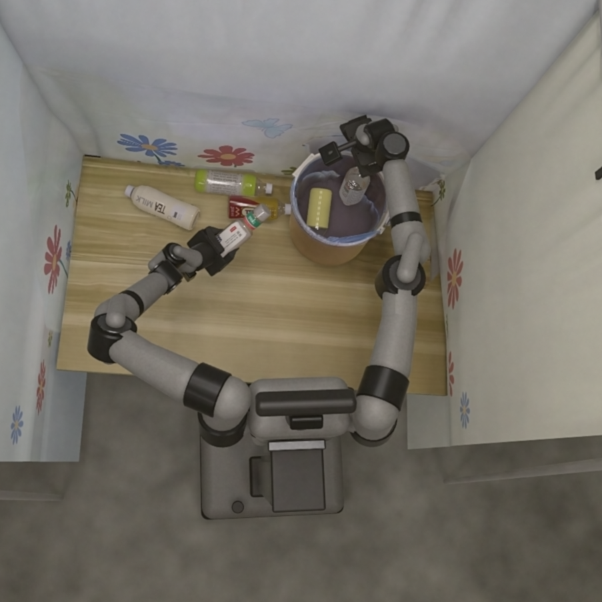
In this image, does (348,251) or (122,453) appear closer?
(348,251)

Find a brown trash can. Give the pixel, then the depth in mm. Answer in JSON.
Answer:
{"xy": [332, 255], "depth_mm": 2070}

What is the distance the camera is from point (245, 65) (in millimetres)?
1593

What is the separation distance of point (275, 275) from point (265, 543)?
1.083m

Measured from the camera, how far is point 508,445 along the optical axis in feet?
9.514

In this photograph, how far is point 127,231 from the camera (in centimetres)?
217.6

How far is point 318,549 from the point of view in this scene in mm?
2769

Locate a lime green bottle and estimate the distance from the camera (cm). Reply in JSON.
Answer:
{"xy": [226, 179], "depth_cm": 216.6}

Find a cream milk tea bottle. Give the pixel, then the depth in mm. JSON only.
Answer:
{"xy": [157, 205], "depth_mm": 2137}

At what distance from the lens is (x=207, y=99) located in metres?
1.770

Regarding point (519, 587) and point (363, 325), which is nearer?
point (363, 325)

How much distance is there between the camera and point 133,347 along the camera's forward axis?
4.789 ft

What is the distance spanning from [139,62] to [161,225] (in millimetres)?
643

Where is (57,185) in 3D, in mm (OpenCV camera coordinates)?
(-607, -288, 1959)

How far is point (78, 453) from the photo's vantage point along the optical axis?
250.9 centimetres

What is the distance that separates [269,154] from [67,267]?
635mm

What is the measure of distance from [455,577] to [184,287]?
148.0 cm

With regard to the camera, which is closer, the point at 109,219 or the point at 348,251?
the point at 348,251

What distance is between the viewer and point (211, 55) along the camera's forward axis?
1560mm

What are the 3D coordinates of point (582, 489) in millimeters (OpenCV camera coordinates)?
(1033, 693, 2890)
